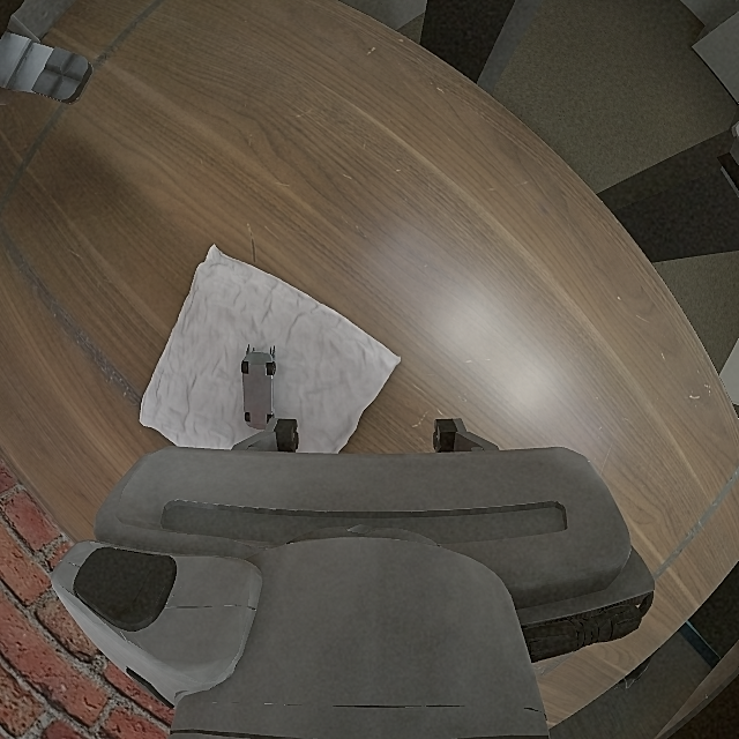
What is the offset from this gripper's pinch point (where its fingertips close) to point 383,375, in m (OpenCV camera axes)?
(0.015, -0.028, 0.122)

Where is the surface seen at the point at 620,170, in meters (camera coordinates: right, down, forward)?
(0.978, -0.776, 1.100)

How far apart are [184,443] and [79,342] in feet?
0.569

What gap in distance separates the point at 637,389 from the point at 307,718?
0.424m

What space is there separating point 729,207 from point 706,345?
50.84 inches

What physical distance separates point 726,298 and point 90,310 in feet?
6.977

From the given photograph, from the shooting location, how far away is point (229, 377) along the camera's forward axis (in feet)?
1.097

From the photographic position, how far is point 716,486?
14.02 inches

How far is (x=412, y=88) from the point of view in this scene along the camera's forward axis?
0.298m

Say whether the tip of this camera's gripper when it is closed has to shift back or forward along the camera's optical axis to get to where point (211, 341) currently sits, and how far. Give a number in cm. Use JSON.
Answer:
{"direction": "forward", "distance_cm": 11.9}

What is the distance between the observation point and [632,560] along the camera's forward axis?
10.2 centimetres

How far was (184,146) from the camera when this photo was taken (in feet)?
1.003

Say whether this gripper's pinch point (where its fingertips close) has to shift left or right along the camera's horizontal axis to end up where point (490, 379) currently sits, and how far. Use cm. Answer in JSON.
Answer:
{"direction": "right", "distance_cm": 11.3}

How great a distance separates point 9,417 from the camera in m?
0.348

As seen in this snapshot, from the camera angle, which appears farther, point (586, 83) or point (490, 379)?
point (586, 83)

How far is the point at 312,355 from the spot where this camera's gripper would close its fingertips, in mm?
140

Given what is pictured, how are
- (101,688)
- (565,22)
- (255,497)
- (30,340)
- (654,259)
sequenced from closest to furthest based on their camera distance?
(255,497)
(101,688)
(30,340)
(654,259)
(565,22)

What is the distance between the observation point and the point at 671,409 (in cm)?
34.0

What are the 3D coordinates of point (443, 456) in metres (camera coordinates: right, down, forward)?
(0.031, 0.036, 0.150)

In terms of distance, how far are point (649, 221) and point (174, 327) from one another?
755mm

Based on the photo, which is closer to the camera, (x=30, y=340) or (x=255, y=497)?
(x=255, y=497)

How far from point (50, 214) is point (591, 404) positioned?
0.652 meters

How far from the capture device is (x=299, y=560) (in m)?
0.072

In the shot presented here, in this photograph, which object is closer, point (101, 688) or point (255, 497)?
point (255, 497)

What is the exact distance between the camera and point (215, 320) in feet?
1.058

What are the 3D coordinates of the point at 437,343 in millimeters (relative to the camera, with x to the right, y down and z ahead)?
(60, -23, 332)

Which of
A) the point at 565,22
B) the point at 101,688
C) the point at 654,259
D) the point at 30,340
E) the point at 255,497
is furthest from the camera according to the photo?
the point at 565,22
